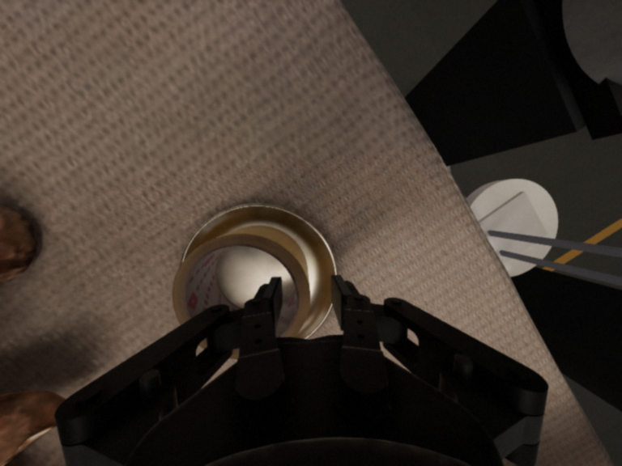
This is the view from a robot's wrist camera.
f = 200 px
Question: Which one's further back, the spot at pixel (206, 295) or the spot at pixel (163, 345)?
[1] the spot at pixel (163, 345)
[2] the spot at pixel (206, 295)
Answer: 2

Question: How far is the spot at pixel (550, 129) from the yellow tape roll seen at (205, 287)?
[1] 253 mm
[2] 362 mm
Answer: 2

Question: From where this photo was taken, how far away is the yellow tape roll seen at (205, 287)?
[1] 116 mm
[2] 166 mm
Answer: 2

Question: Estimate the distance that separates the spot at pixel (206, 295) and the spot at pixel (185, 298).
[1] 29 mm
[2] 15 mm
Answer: 1

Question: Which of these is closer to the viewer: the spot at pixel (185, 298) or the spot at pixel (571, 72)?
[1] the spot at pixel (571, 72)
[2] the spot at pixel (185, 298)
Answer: 2

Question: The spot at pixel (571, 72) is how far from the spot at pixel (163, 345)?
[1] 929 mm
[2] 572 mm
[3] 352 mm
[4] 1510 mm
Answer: 3

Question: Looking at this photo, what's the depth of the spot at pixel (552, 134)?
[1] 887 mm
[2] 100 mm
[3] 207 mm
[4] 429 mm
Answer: 3

